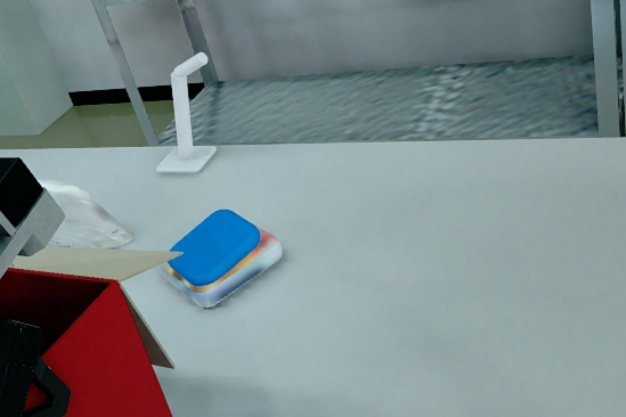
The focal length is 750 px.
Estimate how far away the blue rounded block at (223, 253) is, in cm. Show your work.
True size ≈ 11.3 cm
Endpoints: (180, 290), (257, 226)
Apparent size = sqrt((257 - 180)^2 + (290 - 226)^2) = 100 px
Depth = focal length * true size / apparent size = 750 * 11.3 / 100 = 84.8 cm
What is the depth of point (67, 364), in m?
0.43
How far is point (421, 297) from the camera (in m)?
0.75
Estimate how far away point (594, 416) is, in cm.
58.4
